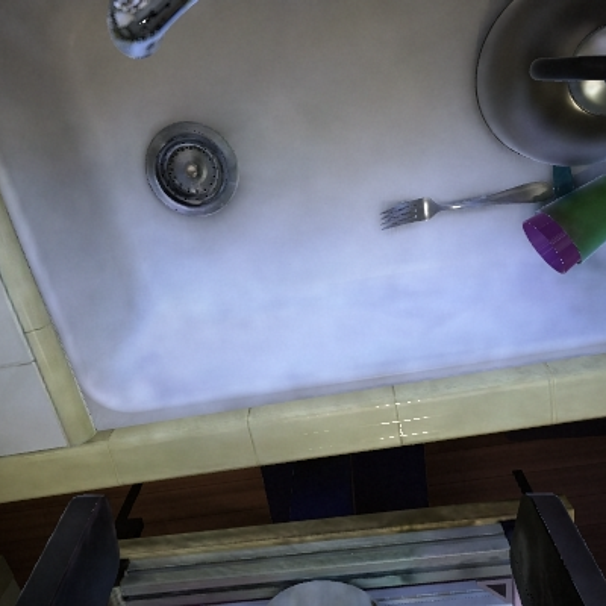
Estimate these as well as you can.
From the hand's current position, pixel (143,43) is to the left.
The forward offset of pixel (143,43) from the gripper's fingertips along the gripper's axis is 202 mm.
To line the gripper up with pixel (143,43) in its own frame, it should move 85 mm to the left and 95 mm up.
